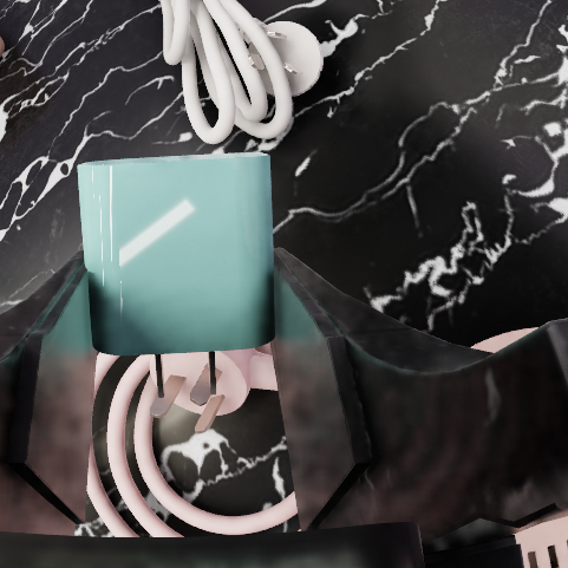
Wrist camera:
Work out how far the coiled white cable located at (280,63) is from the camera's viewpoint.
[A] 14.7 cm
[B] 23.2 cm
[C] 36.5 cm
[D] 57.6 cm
B
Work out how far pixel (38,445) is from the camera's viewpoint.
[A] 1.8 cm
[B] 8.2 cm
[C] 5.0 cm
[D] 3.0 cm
B
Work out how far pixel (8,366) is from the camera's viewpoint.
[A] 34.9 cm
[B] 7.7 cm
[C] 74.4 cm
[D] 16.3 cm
B
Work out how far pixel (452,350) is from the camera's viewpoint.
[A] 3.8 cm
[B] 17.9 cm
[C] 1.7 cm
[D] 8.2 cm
D
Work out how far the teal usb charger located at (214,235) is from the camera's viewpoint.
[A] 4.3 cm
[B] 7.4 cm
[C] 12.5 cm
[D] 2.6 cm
C
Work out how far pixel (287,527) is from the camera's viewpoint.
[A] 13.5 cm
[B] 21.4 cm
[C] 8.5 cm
B
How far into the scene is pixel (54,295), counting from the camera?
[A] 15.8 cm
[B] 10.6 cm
B
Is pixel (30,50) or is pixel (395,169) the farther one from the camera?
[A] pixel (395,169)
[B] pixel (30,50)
B
